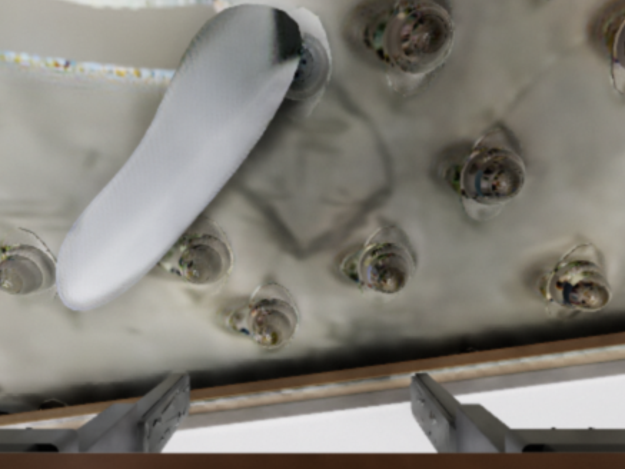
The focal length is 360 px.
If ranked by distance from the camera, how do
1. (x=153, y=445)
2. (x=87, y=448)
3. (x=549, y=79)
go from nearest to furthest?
(x=87, y=448) → (x=153, y=445) → (x=549, y=79)

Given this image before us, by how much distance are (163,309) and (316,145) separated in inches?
4.90

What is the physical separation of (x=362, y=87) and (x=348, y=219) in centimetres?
6.3

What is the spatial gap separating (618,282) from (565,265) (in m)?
0.03

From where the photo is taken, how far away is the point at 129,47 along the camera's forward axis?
6.20 inches

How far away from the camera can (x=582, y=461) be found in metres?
0.06

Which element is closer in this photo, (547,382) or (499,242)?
(547,382)

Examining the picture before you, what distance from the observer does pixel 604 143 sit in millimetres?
171

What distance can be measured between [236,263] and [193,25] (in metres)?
0.11

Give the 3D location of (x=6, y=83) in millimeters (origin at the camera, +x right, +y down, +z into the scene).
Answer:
(-139, -69, 163)

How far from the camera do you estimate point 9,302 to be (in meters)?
0.20

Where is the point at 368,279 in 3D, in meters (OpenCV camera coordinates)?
(0.029, 0.023, 0.189)

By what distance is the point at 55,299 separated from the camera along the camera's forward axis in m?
0.20

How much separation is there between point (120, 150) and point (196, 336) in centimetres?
10.9

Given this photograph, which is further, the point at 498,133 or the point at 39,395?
the point at 39,395

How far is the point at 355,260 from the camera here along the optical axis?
193 mm

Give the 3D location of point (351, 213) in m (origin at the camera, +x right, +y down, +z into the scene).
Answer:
(0.020, -0.011, 0.184)

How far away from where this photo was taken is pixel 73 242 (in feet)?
0.55

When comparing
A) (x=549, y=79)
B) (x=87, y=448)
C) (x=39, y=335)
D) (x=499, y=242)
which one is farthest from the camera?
(x=39, y=335)

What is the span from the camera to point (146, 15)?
153 millimetres

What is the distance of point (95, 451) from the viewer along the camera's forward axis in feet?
0.27

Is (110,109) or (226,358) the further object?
(226,358)

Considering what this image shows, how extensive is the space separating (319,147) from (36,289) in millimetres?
165
